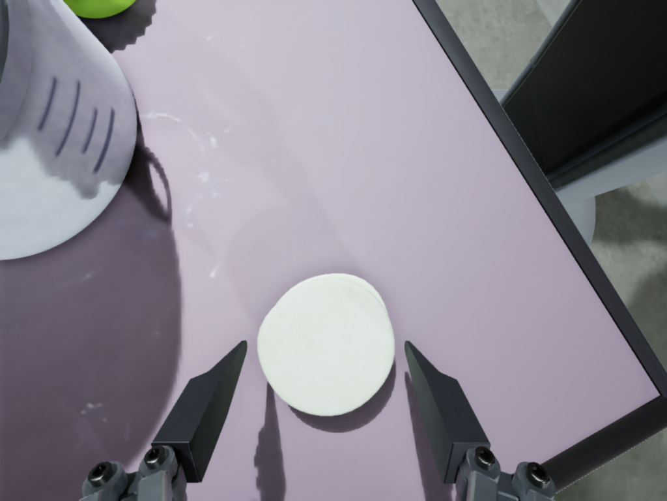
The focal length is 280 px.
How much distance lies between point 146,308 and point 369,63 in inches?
8.85

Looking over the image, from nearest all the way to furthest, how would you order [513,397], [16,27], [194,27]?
[16,27] → [513,397] → [194,27]

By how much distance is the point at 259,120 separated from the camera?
192 mm

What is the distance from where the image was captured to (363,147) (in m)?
0.190

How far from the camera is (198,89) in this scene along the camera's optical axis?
0.194 meters

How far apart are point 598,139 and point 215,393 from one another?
0.420 m

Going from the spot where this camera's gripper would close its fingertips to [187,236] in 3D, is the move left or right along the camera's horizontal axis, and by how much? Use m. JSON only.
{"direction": "left", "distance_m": 0.093}

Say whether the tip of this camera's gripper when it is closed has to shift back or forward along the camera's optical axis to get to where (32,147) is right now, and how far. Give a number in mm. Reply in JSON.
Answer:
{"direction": "back", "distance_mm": 25}

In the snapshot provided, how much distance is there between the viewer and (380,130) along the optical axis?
0.628 feet

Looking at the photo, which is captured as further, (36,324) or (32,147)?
(36,324)

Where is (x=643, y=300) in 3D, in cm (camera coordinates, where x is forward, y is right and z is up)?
(96.7, 107.8, -17.3)

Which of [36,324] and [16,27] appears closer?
[16,27]

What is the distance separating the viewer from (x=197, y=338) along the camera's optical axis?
17.9cm

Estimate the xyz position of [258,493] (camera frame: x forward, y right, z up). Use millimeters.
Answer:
(170, -46, -148)

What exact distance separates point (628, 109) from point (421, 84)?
0.722ft

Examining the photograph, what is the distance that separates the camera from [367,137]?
0.626ft

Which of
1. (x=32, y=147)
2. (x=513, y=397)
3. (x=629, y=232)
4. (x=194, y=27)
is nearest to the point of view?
(x=32, y=147)

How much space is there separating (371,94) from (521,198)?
0.124 m

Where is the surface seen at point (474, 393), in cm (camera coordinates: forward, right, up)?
(17.5, 8.9, -9.0)

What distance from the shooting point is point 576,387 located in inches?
6.90

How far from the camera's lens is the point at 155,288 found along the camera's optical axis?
18.2cm

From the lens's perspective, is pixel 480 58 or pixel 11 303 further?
pixel 480 58

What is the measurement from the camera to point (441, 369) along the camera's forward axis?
0.176m

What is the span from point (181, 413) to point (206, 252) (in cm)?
10.7

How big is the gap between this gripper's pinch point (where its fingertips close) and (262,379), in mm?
58

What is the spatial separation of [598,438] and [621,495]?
1.251 meters

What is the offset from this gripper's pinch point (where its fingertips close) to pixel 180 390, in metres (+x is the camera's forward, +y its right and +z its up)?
(0.022, -0.092, -0.041)
